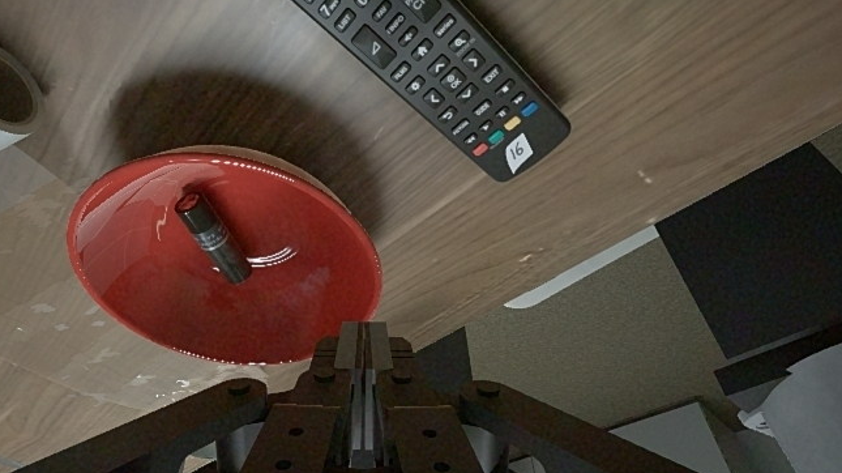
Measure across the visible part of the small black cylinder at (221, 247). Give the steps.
True span ≈ 6.3 cm
Edge pixels: (183, 196), (245, 279)
Span in pixels = √((245 - 183)² + (279 - 196)²) = 104 px
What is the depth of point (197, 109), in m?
0.258
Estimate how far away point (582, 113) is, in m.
0.256
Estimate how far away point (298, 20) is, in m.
0.225
